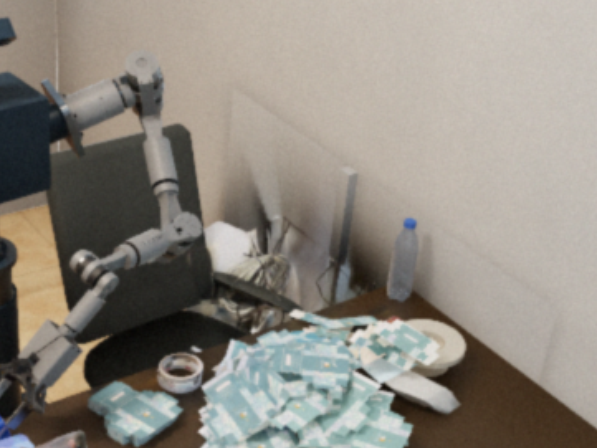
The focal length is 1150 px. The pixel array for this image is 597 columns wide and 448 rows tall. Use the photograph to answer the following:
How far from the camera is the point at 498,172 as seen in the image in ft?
8.451

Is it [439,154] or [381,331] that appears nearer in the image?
[381,331]

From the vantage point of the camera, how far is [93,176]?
118.61 inches

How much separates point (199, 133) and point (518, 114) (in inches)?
54.26

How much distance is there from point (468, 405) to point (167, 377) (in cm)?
66.3

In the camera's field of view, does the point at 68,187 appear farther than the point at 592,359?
Yes

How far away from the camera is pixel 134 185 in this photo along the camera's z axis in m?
3.096

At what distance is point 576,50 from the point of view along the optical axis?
7.596ft

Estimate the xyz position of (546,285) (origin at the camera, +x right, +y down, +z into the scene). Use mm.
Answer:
(552, 136, 2534)

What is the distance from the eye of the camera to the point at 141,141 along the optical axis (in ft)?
10.151

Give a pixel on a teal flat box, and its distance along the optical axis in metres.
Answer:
[334, 374], 2.408 metres

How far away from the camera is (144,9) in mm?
3710

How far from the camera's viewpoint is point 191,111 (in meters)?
3.626

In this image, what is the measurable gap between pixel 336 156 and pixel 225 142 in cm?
55.1

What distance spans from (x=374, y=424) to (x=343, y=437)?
7.5 centimetres

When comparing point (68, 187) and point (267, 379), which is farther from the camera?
point (68, 187)

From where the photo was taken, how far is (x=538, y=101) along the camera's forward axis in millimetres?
2430

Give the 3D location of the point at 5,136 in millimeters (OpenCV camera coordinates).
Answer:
(-600, -179, 2379)
